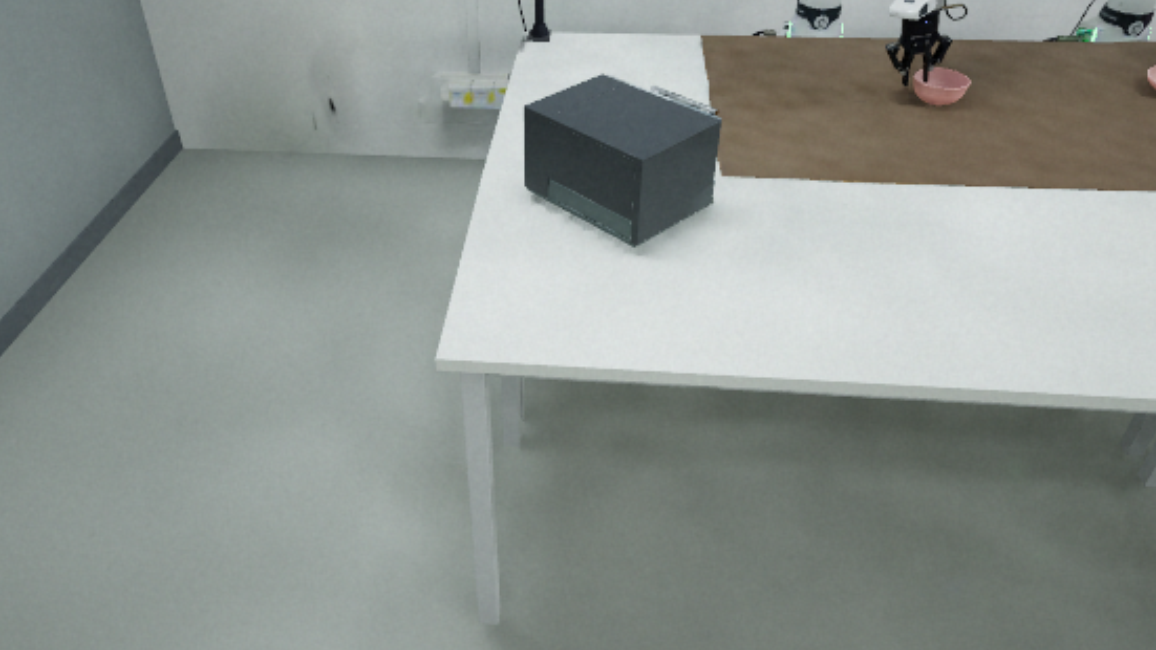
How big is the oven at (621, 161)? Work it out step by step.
Actual size ≈ 36.4 cm
Edge pixels: (524, 138), (715, 183)
Size in the image = √((715 − 524)² + (183 − 138)²) = 196 px
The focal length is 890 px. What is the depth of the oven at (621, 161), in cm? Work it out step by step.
Depth = focal length × actual size / size in the image = 890 × 36.4 / 196 = 165.3 cm
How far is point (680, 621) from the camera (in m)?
1.83
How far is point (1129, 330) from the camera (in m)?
1.39
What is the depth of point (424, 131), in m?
3.40
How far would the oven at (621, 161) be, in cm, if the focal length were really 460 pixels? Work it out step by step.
Depth = focal length × actual size / size in the image = 460 × 36.4 / 196 = 85.4 cm
